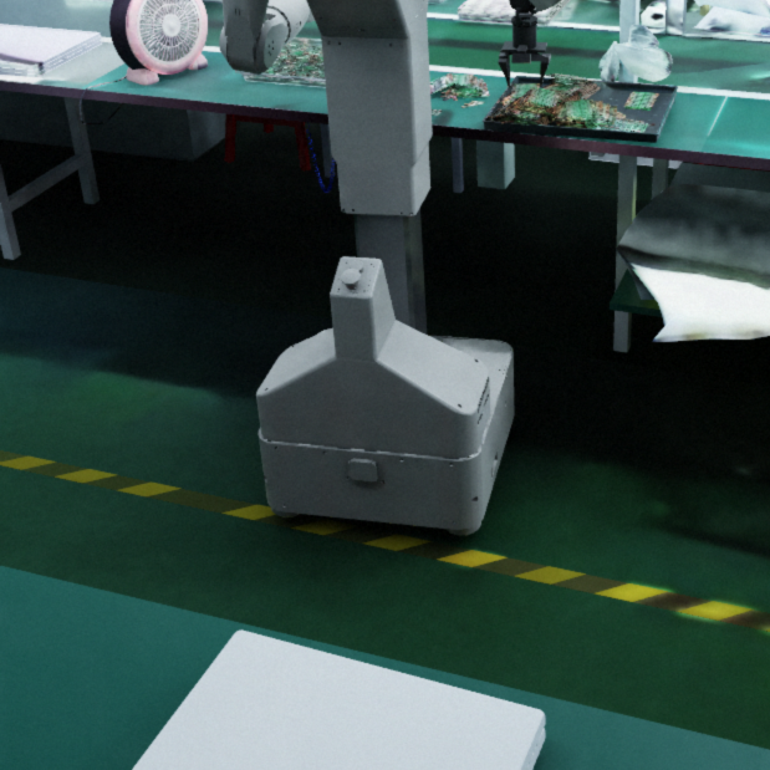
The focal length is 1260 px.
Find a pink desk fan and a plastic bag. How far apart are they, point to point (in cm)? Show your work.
Pink desk fan: pixel (153, 10), depth ~ 316.0 cm
Plastic bag: pixel (652, 64), depth ~ 303.6 cm
Offset across the image ~ 124.8 cm
Depth offset = 316.0 - 303.6 = 12.4 cm
Straight-line distance = sqrt(offset across the image**2 + depth offset**2) = sqrt(124.8**2 + 12.4**2) = 125.4 cm
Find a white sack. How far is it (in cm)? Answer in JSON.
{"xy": [729, 282], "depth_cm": 277.3}
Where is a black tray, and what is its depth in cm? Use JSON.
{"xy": [610, 90], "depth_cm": 307.3}
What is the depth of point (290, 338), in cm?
357.8
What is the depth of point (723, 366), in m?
3.39
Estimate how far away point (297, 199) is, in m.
4.42
